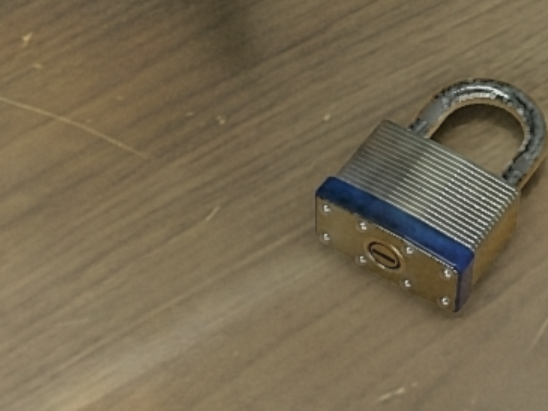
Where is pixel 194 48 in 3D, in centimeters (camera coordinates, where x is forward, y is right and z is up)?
(66.9, -2.6, 5.1)

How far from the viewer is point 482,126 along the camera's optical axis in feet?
2.119

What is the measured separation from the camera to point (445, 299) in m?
0.599

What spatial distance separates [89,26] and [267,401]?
0.510 feet

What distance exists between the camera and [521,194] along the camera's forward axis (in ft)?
2.068

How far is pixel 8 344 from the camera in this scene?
0.608 metres

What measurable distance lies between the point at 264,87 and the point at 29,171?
0.264 feet

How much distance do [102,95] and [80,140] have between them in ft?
0.062

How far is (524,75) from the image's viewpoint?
65.7 cm

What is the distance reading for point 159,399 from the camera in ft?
1.951

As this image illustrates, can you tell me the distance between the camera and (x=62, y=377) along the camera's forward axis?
60.1cm

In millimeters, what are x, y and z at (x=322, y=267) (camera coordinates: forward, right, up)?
(618, 15, -19)

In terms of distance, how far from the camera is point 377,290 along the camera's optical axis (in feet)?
2.010

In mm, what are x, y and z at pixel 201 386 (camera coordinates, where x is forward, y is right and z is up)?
(597, -21, -53)

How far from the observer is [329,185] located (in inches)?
23.75
